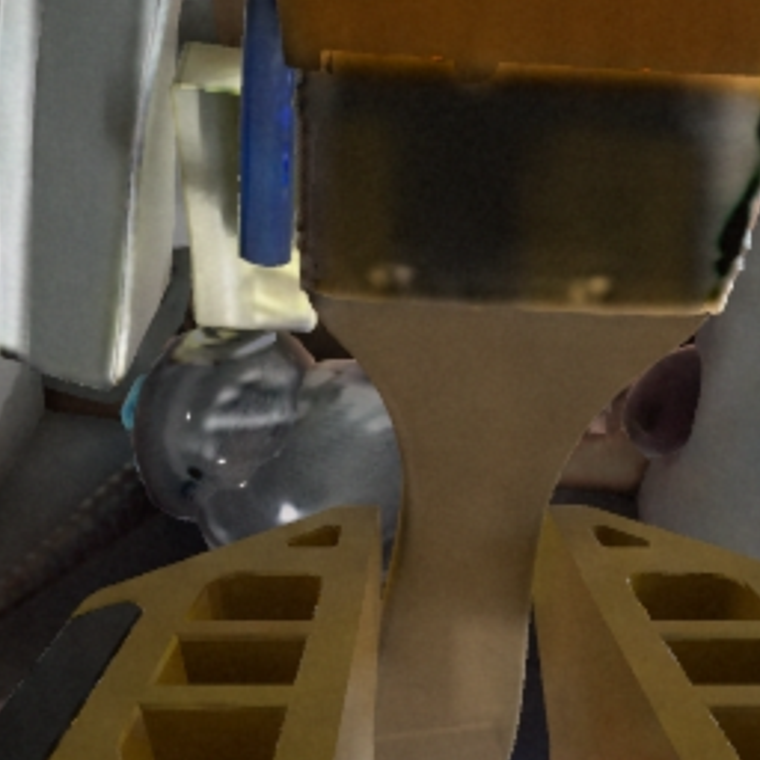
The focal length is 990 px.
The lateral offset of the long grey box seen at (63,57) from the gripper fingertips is 7 centimetres left.
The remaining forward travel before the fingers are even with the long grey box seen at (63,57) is 11 centimetres.
